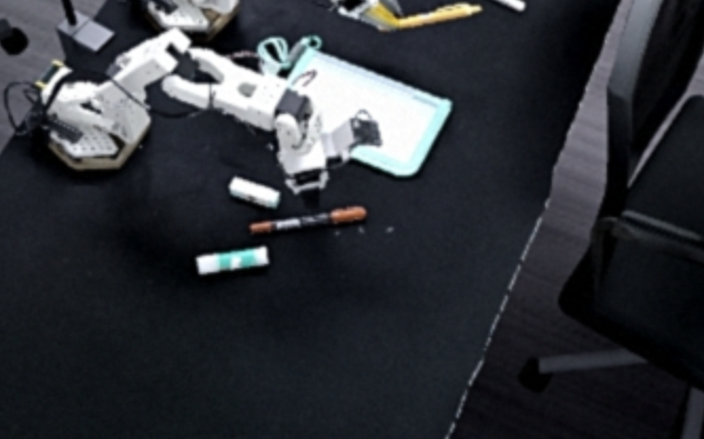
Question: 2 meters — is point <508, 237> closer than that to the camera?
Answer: Yes

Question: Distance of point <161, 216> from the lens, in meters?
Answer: About 1.42 meters

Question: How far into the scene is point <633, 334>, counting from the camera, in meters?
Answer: About 1.67 meters

